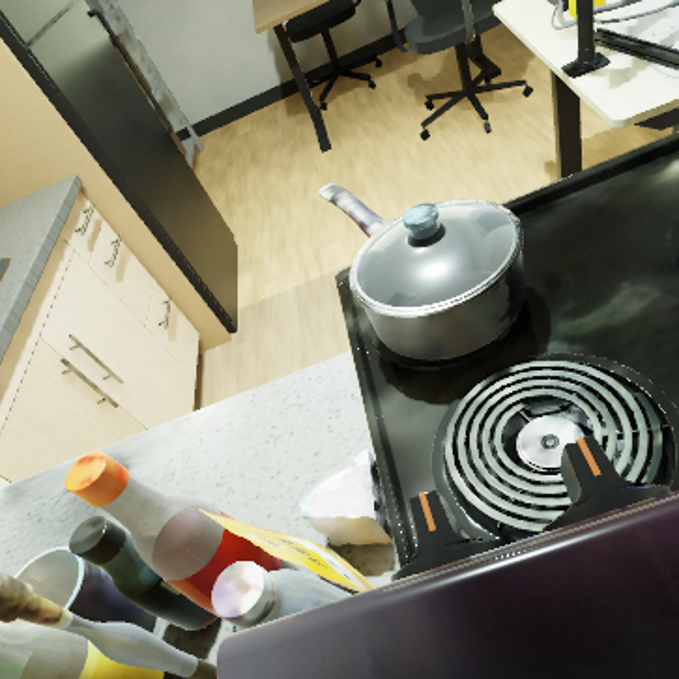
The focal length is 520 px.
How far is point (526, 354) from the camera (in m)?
0.567
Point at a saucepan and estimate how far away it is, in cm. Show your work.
Location: (464, 328)
Edge pixels: (381, 340), (525, 292)
Apparent span = √((525 - 381)² + (340 - 292)²) = 152 px
Physical span ≈ 16.6 cm
Depth = focal length × physical span / apparent span = 520 × 16.6 / 152 = 56.8 cm
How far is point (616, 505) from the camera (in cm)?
18.6
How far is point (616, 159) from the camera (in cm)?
70.5
